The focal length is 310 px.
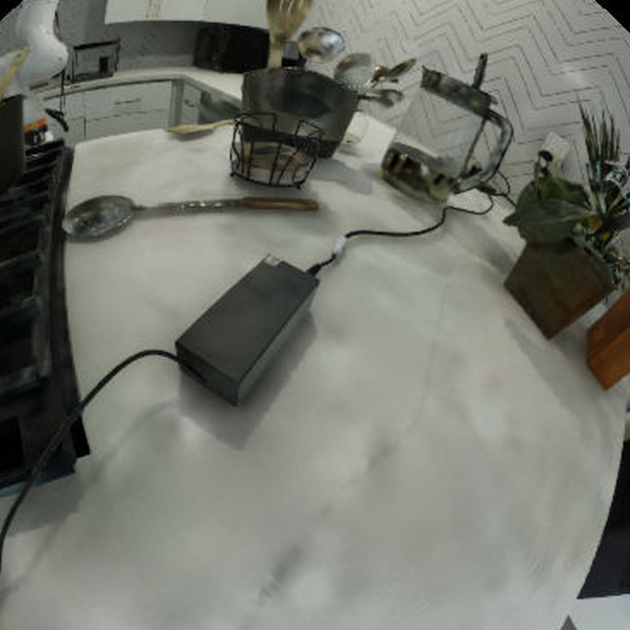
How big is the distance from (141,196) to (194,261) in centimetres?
14.8

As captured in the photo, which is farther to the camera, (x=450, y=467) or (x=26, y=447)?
(x=450, y=467)

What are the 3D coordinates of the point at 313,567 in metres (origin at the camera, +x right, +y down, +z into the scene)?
(0.000, 0.137, 0.126)

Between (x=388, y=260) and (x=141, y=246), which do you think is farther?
(x=388, y=260)

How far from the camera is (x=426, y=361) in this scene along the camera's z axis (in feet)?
0.827

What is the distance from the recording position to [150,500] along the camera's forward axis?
4.98 inches

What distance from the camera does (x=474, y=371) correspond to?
0.262 m

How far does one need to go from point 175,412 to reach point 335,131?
51.8cm

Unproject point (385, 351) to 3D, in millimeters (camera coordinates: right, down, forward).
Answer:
(58, 29, 246)

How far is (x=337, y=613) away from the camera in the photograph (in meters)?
0.108

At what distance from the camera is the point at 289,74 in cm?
38.3

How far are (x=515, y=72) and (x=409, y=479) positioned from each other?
3.898 feet

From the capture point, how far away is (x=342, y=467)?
0.563ft

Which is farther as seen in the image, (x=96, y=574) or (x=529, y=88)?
(x=529, y=88)

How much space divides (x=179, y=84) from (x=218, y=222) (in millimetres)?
1806

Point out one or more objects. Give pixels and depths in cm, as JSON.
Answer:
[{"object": "glass kettle", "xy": [430, 145], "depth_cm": 44.5}, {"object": "wooden spatula", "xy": [284, 30], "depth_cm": 30.3}, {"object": "black power adapter", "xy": [237, 316], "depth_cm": 18.6}, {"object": "pan", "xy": [6, 170], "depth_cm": 20.1}, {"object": "potted plant", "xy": [557, 248], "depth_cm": 30.7}]

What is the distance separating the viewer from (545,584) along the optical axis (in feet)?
0.416

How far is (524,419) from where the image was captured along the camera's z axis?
0.785 ft
